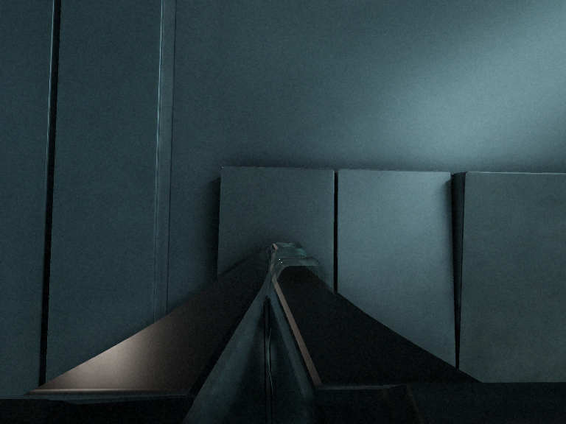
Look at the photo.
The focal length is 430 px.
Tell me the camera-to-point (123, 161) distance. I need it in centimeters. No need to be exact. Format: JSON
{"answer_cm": 10}
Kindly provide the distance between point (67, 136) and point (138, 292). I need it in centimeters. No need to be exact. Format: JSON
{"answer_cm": 4}
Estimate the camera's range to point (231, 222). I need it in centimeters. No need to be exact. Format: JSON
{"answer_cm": 10}
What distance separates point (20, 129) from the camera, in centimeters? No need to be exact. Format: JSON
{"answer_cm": 10}
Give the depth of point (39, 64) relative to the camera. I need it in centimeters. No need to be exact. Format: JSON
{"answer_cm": 10}
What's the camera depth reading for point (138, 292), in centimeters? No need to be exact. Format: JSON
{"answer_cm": 10}
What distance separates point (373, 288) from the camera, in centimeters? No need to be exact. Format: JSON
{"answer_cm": 10}
